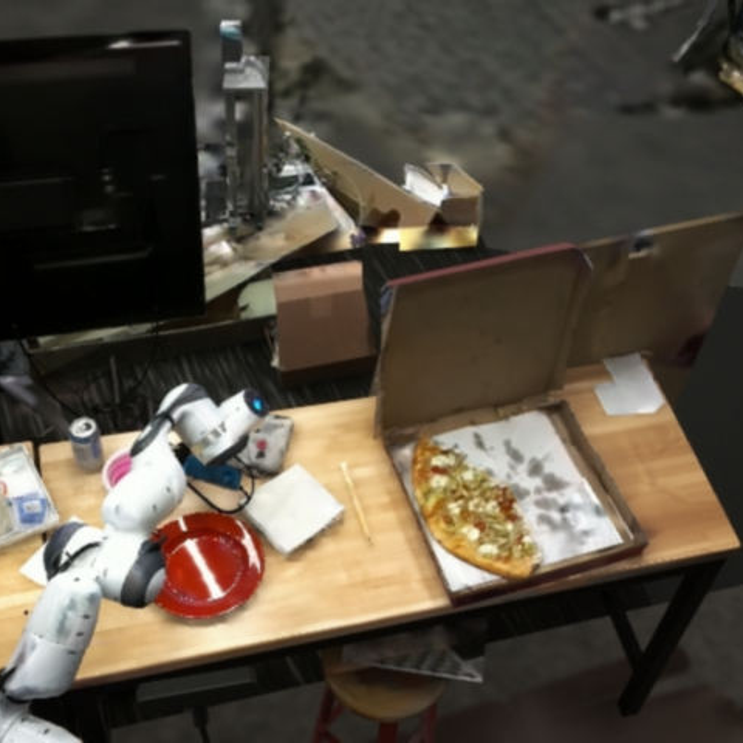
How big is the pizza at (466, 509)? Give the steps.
Real size ≈ 36.2 cm
Opposite edges: (411, 473), (543, 560)
Apparent size = √((543 − 411)² + (560 − 473)²) = 158 px
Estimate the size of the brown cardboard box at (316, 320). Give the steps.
Real size ≈ 39.7 cm
Opposite edges: (308, 268), (327, 380)
Apparent size = √((327 − 308)² + (380 − 268)²) = 114 px
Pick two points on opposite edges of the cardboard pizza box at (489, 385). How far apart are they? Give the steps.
Real size ≈ 71.7 cm
Opposite edges: (465, 264), (531, 587)
Apparent size = √((531 − 465)² + (587 − 264)²) = 330 px
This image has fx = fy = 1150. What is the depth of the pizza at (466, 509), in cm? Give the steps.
Depth = focal length × real size ÷ apparent size = 1150 × 36.2 ÷ 158 = 263.5 cm
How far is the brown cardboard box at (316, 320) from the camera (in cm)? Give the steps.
Depth = focal length × real size ÷ apparent size = 1150 × 39.7 ÷ 114 = 400.5 cm
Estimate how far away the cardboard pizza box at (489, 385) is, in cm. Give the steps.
Depth = focal length × real size ÷ apparent size = 1150 × 71.7 ÷ 330 = 249.9 cm
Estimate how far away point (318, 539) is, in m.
2.524
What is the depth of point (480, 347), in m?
2.675
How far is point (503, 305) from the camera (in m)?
2.628
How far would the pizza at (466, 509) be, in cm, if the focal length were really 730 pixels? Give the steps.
Depth = focal length × real size ÷ apparent size = 730 × 36.2 ÷ 158 = 167.3 cm
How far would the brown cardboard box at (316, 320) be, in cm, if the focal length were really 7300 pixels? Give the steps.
Depth = focal length × real size ÷ apparent size = 7300 × 39.7 ÷ 114 = 2542.2 cm
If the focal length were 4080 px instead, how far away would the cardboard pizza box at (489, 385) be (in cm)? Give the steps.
Depth = focal length × real size ÷ apparent size = 4080 × 71.7 ÷ 330 = 886.5 cm
